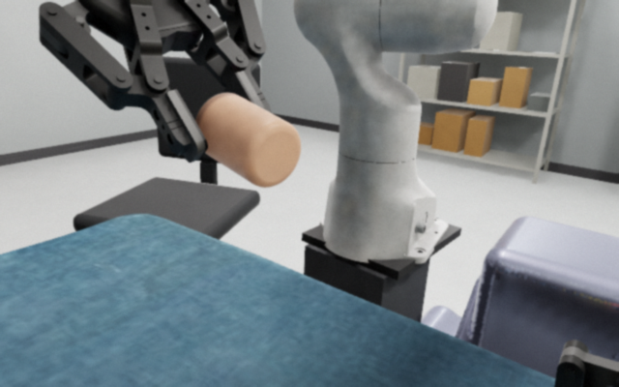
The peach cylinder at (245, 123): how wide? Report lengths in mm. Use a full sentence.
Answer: The peach cylinder at (245, 123) is roughly 37 millimeters across.
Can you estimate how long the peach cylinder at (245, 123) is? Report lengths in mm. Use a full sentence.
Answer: The true length of the peach cylinder at (245, 123), not its pixel size, is 64 millimeters.
